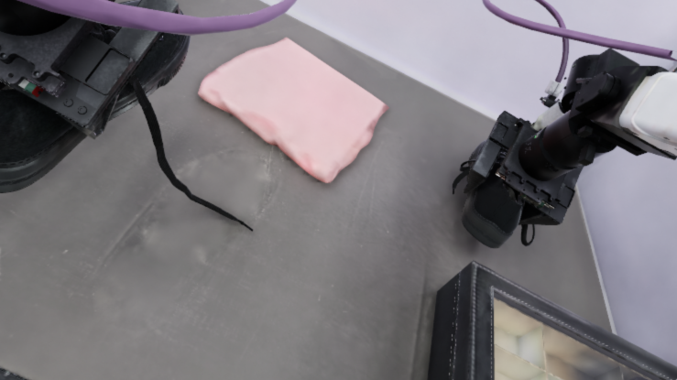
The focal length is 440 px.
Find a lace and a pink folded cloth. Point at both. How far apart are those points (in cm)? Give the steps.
Lace: at (141, 101), depth ~ 37.1 cm
Pink folded cloth: at (336, 121), depth ~ 69.3 cm
Gap in the image plane ~ 16.5 cm
Depth gap = 69.3 - 37.1 = 32.2 cm
Straight-line distance = sqrt(gap in the image plane**2 + depth gap**2) = sqrt(16.5**2 + 32.2**2) = 36.2 cm
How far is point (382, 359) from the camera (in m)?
0.471
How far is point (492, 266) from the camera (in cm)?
62.8
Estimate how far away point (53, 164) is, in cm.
31.1
